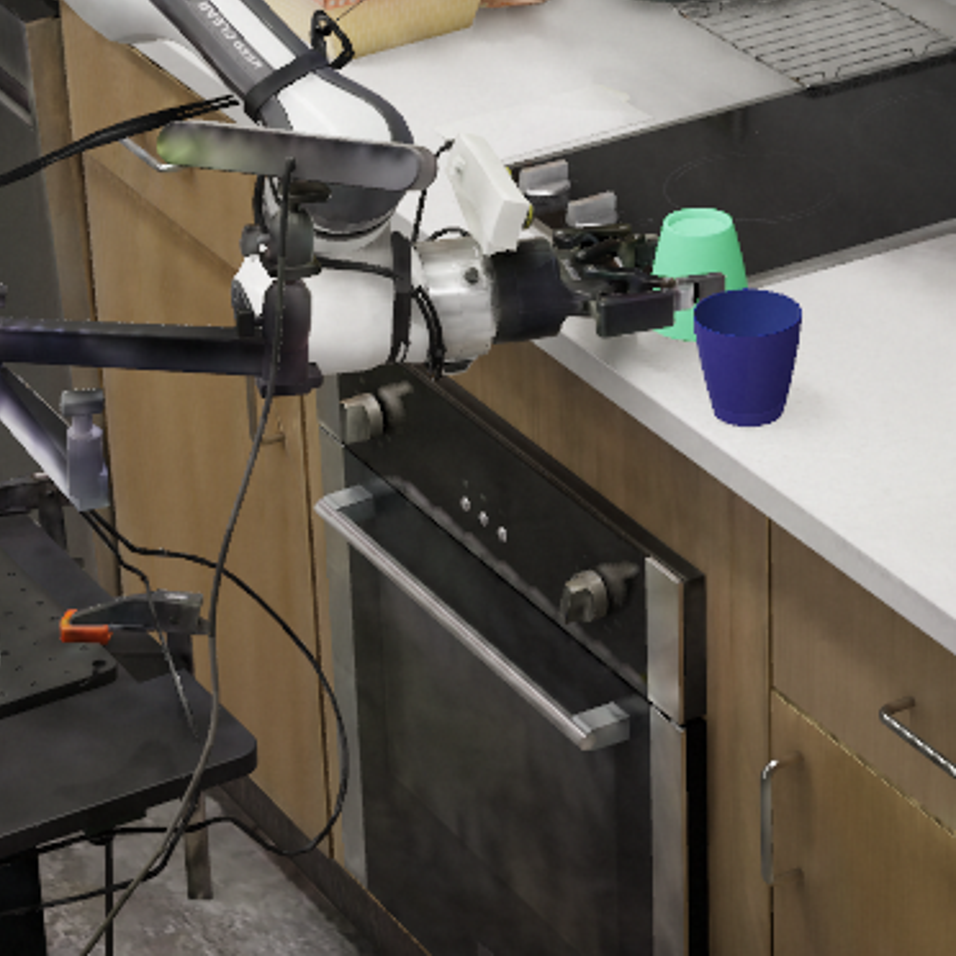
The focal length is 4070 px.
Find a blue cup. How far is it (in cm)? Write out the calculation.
Position in the image: (761, 348)
Opposite edges: (747, 287), (747, 425)
Span in the image = 425 - 287 = 138 px
Actual span ≈ 10.2 cm
Distance = focal length * actual span / span in the image = 4070 * 10.2 / 138 = 300.8 cm
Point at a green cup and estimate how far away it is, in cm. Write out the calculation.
Position in the image: (702, 250)
Opposite edges: (660, 236), (739, 253)
Span in the image = sqrt((739 - 660)^2 + (253 - 236)^2) = 81 px
Actual span ≈ 5.9 cm
Distance = focal length * actual span / span in the image = 4070 * 5.9 / 81 = 296.5 cm
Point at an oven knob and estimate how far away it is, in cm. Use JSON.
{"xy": [592, 597], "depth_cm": 309.3}
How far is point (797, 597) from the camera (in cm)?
288.5
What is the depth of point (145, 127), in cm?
303.0
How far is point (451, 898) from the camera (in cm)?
352.8
